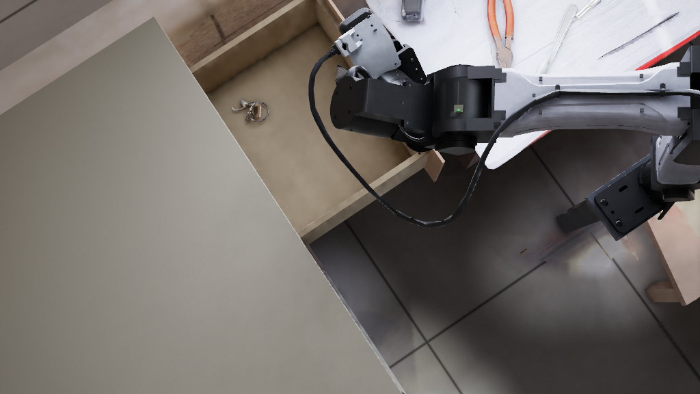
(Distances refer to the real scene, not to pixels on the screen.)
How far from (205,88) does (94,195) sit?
27.6 cm

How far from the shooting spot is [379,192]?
107.3 centimetres

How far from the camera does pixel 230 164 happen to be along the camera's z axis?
921mm

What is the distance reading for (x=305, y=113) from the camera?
1.131 meters

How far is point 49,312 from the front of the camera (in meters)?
0.902

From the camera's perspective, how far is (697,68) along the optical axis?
2.207 feet

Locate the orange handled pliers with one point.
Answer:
(502, 60)

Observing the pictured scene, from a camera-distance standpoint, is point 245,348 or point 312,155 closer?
point 245,348

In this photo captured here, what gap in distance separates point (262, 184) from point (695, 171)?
543 millimetres

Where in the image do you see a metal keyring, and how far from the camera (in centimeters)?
(258, 107), 113.1 centimeters

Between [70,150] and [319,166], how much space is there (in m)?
0.363

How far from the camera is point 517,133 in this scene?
0.743 metres

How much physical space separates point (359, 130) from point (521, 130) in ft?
0.546

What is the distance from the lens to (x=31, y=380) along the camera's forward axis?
891 mm

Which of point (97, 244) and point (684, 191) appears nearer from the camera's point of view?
point (97, 244)

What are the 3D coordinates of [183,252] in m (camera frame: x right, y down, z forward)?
(-0.208, 0.069, 0.907)

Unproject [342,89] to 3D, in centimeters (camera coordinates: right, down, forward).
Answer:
(-0.8, -11.4, 77.2)

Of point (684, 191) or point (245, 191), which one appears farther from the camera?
point (684, 191)

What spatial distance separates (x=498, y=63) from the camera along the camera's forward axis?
115.1 centimetres
